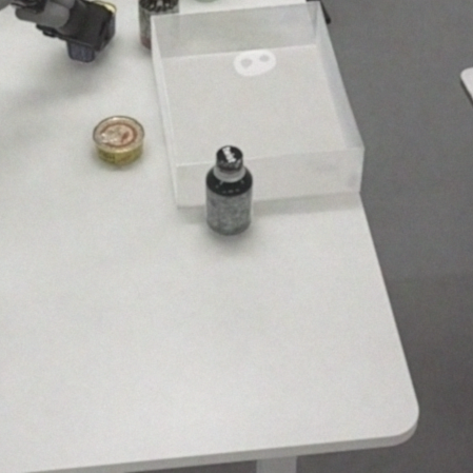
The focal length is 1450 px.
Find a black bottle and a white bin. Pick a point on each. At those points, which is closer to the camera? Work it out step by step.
Black bottle: at (232, 190), depth ≈ 193.5 cm
White bin: at (218, 91), depth ≈ 221.5 cm
Comparison: 193.5 < 221.5
Closer: black bottle
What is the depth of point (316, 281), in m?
1.94
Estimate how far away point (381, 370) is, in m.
1.83
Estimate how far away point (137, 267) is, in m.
1.97
